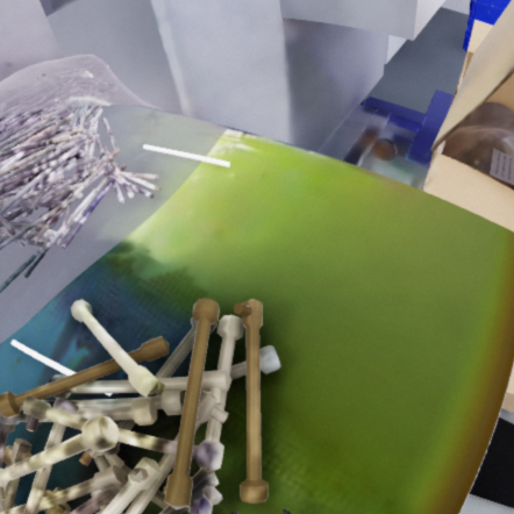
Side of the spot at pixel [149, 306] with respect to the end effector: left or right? left
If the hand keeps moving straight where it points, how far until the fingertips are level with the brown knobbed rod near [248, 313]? 0.046 m
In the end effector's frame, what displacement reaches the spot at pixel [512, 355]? right 0.125 m / up 0.040 m / forward 0.035 m
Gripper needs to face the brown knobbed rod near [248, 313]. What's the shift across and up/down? left 0.004 m / up 0.063 m
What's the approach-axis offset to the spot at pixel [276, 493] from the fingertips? 0.014 m
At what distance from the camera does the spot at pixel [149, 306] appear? 0.177 m
